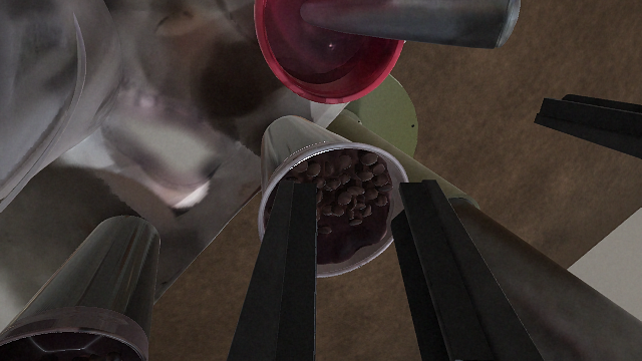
Which one is farther, camera-wise: point (x=381, y=122) or point (x=367, y=230)?
Options: point (x=381, y=122) | point (x=367, y=230)
point (x=381, y=122)
Please compare point (x=599, y=132) and point (x=373, y=216) and say which is nearer to the camera.
Options: point (x=373, y=216) | point (x=599, y=132)
point (x=599, y=132)
From where the camera stands, is point (x=12, y=74) or point (x=311, y=52) closer?
Options: point (x=12, y=74) | point (x=311, y=52)
point (x=12, y=74)
